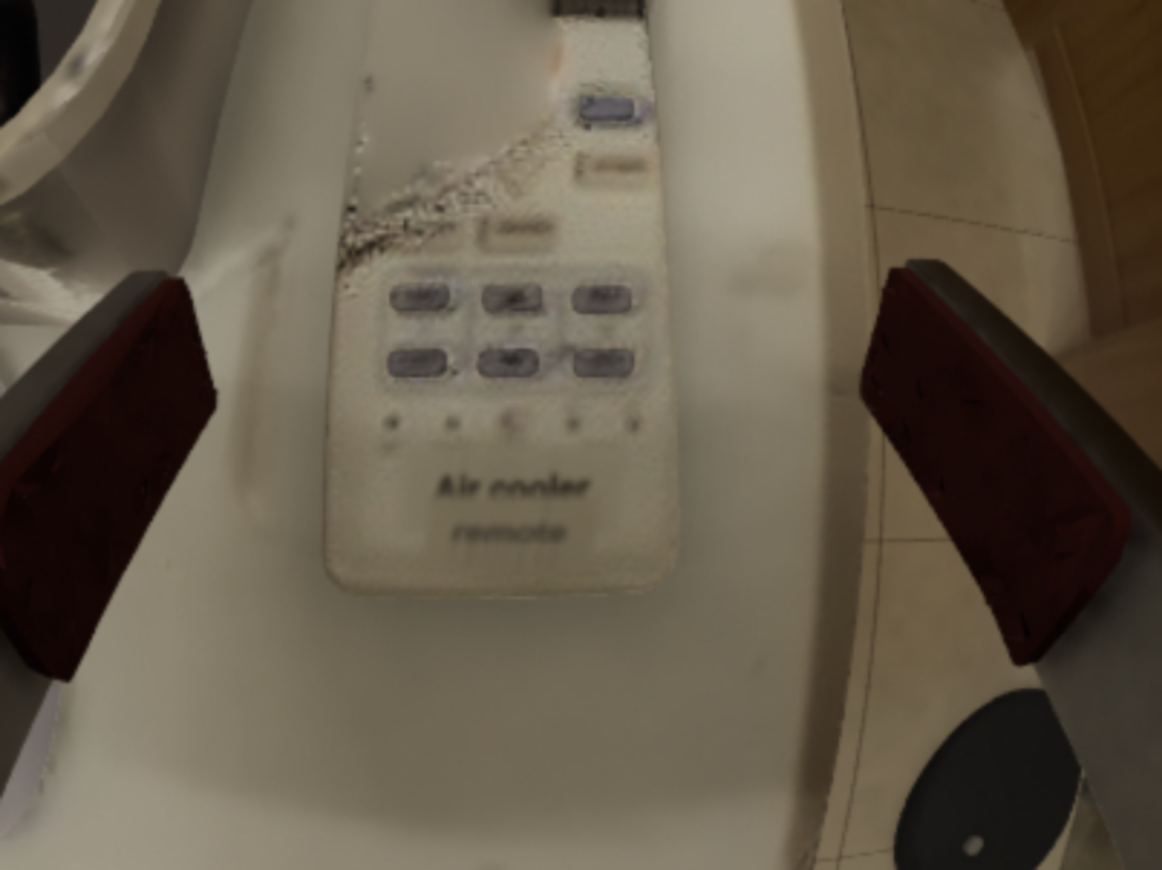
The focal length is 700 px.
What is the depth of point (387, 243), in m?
0.110
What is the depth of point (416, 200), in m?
0.111
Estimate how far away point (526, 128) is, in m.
0.114
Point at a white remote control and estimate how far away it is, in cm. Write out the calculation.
Location: (494, 237)
Endpoints: (338, 230), (668, 230)
Apparent size = 668 - 338 = 330 px
True size ~ 5.4 cm
Depth = focal length * true size / apparent size = 700 * 5.4 / 330 = 11.5 cm
